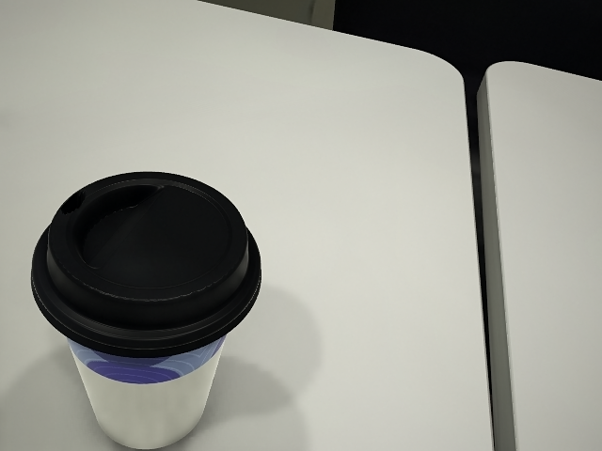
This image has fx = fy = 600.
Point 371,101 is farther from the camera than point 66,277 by 33.5 cm.
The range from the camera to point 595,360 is 33.8 cm.
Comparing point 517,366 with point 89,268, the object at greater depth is point 517,366.
